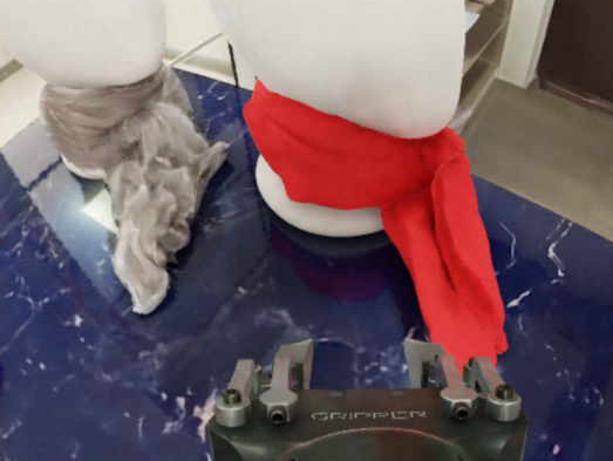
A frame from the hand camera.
- Which is closer to where the photo was taken from, the grey scarf at (163, 151) or point (606, 381)? Answer in a sentence.
- Point (606, 381) is nearer the lens.
- For point (318, 395) and point (430, 316), which is farther from the camera? Answer in a sentence.
- Point (430, 316) is more distant.
- Distance of point (612, 438) from the lens in millimeters? Tell me briefly.
- About 243 millimeters.
- depth check: point (174, 151) beyond point (186, 291)?
- Yep
